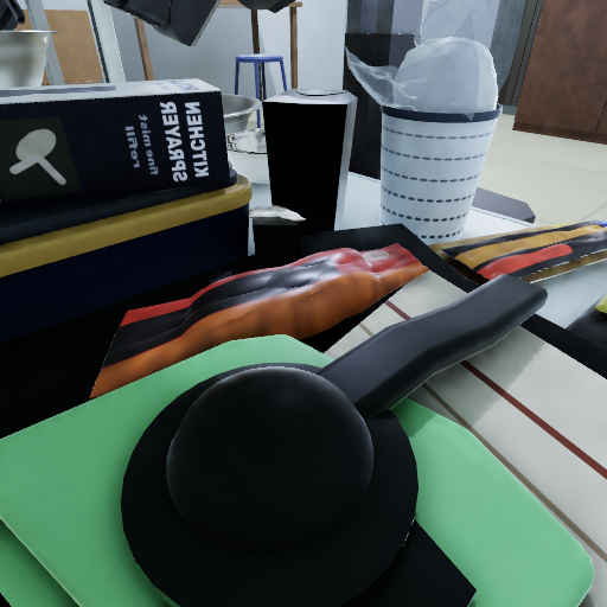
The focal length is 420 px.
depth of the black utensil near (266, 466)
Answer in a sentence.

The camera's distance to the black utensil near (266, 466) comes out to 0.103 m.

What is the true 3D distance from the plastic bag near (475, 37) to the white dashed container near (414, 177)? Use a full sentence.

The plastic bag near (475, 37) and the white dashed container near (414, 177) are 0.121 m apart.

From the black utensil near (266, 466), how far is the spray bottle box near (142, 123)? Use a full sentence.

Between the black utensil near (266, 466) and the spray bottle box near (142, 123), the distance is 0.228 m.

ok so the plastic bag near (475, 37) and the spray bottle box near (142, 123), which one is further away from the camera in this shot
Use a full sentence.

When the plastic bag near (475, 37) and the spray bottle box near (142, 123) are compared by camera distance, the farther is the plastic bag.

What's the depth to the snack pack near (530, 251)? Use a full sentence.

The camera sees the snack pack near (530, 251) at a depth of 0.307 m.

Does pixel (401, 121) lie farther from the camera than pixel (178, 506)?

yes

